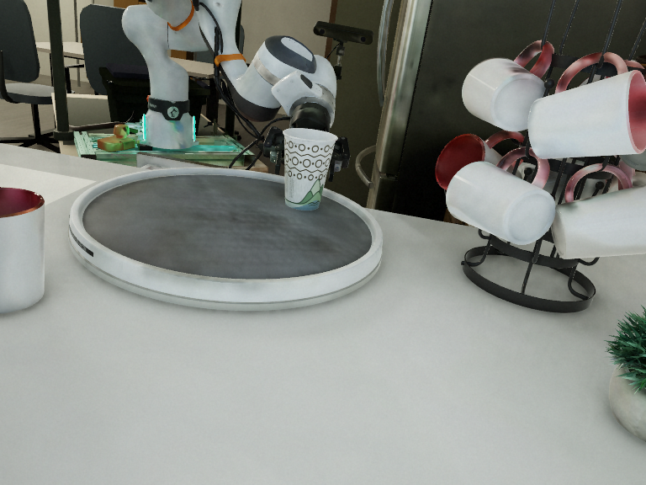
* **distance the grey tray @ column 118, row 237 to the black mug tree @ column 563, row 265:** 598 mm
* **direct distance the patterned paper cup @ column 310, row 152–the potted plant @ column 631, row 356:** 510 mm
* **camera range to the potted plant @ column 631, row 356:** 451 mm
* **deeper of the hanging mug @ column 567, row 134 and the point at column 426, row 199:** The point at column 426, row 199
* **camera range to the patterned paper cup @ column 310, row 152:** 786 mm
* **range to the black mug tree @ column 563, row 265:** 685 mm
